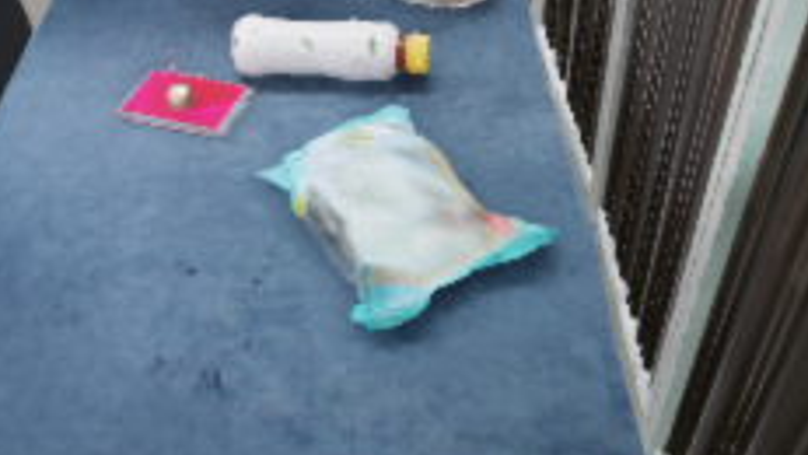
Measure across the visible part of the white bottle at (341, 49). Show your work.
True span ≈ 18.2 cm
Opposite edges: (231, 46), (405, 52)
Apparent span = √((405 - 231)² + (52 - 46)²) = 174 px
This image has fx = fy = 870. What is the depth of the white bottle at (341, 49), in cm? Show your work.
Distance from the camera = focal length · true span / apparent span = 870 · 18.2 / 174 = 91.0 cm
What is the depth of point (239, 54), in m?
0.907
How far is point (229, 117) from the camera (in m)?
0.889
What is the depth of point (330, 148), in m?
0.795
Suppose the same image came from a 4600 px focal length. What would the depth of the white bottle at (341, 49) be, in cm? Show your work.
Distance from the camera = focal length · true span / apparent span = 4600 · 18.2 / 174 = 481.1 cm
